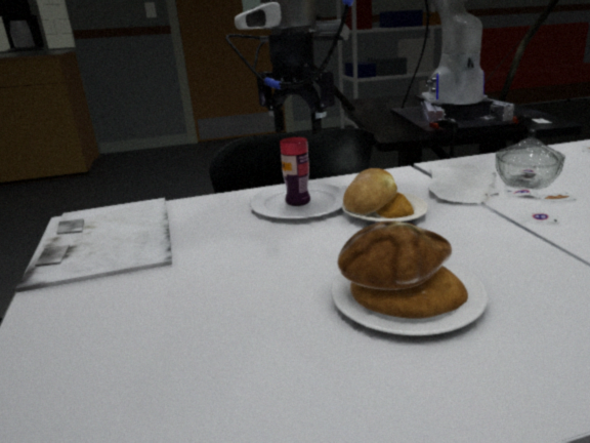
distance from the large brown bread at (416, 251) to the spot at (267, 337): 19 centimetres.
the large brown bread at (416, 251) camera distance: 52 centimetres.
Distance (the clear lid at (546, 155), the white paper napkin at (463, 177)): 16 centimetres.
